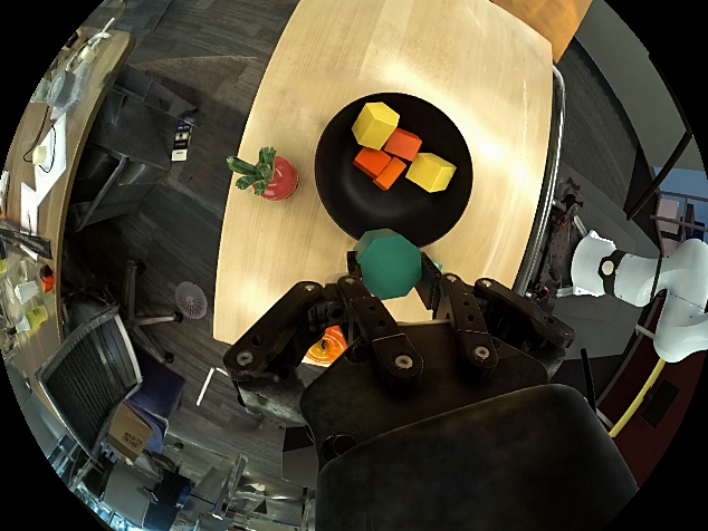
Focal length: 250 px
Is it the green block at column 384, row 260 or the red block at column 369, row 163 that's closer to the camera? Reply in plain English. Measured from the camera, the closer of the green block at column 384, row 260 and the red block at column 369, row 163 is the green block.
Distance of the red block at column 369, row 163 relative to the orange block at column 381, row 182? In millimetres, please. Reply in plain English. The orange block at column 381, row 182 and the red block at column 369, row 163 are 26 mm apart.
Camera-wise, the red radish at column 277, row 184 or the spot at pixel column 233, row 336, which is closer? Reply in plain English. Weighing the red radish at column 277, row 184 against the spot at pixel column 233, row 336 for camera distance, the nearer is the red radish at column 277, row 184.
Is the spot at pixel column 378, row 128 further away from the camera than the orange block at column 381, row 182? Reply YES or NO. NO
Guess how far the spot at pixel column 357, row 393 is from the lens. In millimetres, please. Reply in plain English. The distance from the camera to the spot at pixel column 357, row 393 is 62 mm.
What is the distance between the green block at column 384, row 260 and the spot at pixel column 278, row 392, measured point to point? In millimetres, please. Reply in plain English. The distance of the green block at column 384, row 260 from the spot at pixel column 278, row 392 is about 93 mm.
